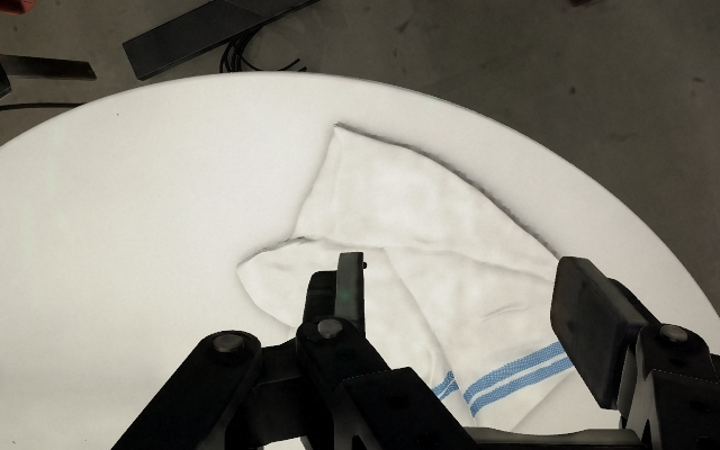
Tell me whether the point at (249, 438) is closer to the camera than the point at (449, 9). Answer yes or no.

Yes.

Depth of the point at (479, 388) from the viewer? Tell me briefly.

20.5 inches or so.

Are the camera and the point at (17, 101) more than 80 inches apart? Answer yes or no.

No.

i need the depth for the point at (124, 439)
Tell me briefly.

Estimated at 3.5 inches.

The point at (177, 356) — depth? Tell me briefly.

Roughly 21.6 inches from the viewpoint.

Please tell me the depth of the point at (666, 87) as seen from the camera. Tell me briefly.

Approximately 44.8 inches.

